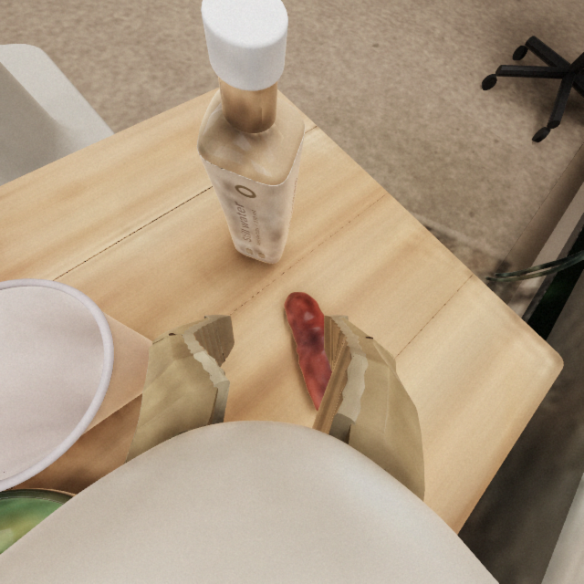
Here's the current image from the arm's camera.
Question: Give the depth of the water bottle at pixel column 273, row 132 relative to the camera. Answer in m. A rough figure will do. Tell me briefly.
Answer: Depth: 0.11 metres.

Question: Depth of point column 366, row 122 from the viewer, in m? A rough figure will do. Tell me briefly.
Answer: 0.99 metres from the camera.

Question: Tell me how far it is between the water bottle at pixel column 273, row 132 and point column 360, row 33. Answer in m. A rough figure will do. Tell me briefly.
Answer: Looks like 1.69 metres.

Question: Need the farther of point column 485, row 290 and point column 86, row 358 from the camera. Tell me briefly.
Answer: I think point column 485, row 290.

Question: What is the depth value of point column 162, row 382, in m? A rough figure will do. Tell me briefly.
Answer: Point column 162, row 382 sits about 0.08 metres away.

